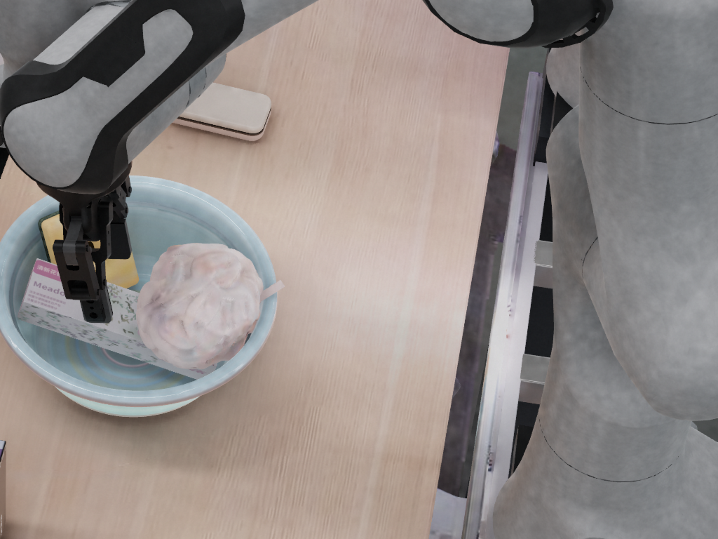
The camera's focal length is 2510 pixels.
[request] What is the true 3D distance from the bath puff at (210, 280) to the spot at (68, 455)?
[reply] 0.18 m
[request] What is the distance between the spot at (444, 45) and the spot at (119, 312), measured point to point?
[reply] 0.47 m
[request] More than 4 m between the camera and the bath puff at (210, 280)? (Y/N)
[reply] N
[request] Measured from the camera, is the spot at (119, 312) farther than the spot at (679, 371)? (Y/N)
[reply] Y
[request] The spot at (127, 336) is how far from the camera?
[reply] 2.00 m
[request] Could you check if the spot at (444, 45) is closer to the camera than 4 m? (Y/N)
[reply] Y
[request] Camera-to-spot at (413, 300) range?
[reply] 2.12 m
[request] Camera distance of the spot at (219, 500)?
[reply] 1.97 m
